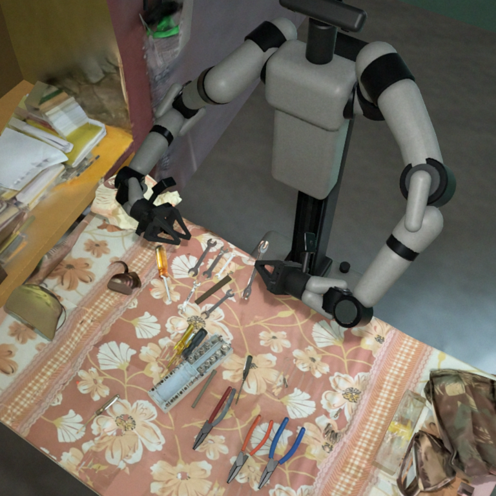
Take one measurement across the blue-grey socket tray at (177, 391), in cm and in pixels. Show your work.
True size ≈ 20.8 cm
Endpoints: (155, 403), (225, 342)
Size in the image = √((225 - 155)² + (403 - 342)²) = 93 px
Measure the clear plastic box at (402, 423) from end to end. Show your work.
True size ≈ 18.1 cm
Endpoints: (381, 470), (417, 394)
Size in the image = √((417 - 381)² + (470 - 394)²) = 84 px
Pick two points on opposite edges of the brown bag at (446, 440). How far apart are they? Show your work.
True size ≈ 24.4 cm
Endpoints: (446, 369), (446, 483)
Size in the image = 483 - 369 = 114 px
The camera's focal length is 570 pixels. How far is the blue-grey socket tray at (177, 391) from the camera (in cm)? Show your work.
Distance from the camera = focal length × true size / size in the image = 570 × 20.8 / 93 = 127.5 cm
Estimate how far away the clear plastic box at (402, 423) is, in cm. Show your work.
Distance from the camera = focal length × true size / size in the image = 570 × 18.1 / 84 = 122.8 cm
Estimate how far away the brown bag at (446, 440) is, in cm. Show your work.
Distance from the camera = focal length × true size / size in the image = 570 × 24.4 / 114 = 122.0 cm
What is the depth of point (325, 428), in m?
1.23
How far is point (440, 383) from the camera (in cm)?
124.6
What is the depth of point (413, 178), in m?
1.01
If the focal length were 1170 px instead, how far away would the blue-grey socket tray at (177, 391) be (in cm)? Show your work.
Distance from the camera = focal length × true size / size in the image = 1170 × 20.8 / 93 = 261.7 cm
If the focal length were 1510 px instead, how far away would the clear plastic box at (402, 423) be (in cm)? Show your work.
Distance from the camera = focal length × true size / size in the image = 1510 × 18.1 / 84 = 325.4 cm
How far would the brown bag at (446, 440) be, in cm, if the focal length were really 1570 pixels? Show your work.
Distance from the camera = focal length × true size / size in the image = 1570 × 24.4 / 114 = 336.0 cm
